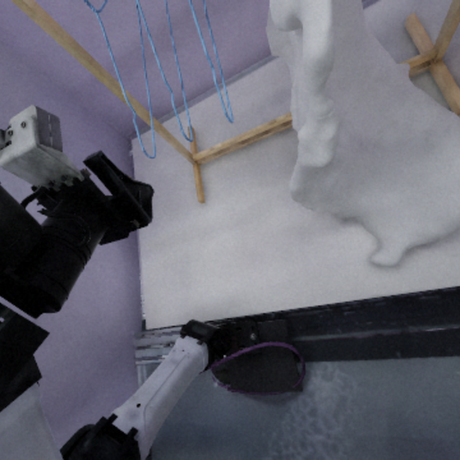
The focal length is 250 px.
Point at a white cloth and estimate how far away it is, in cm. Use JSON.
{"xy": [339, 90], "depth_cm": 44.2}
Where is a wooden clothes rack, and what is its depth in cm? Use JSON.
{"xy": [454, 101], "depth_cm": 50.2}
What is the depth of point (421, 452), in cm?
42.8
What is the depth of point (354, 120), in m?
0.475
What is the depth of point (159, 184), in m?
0.868
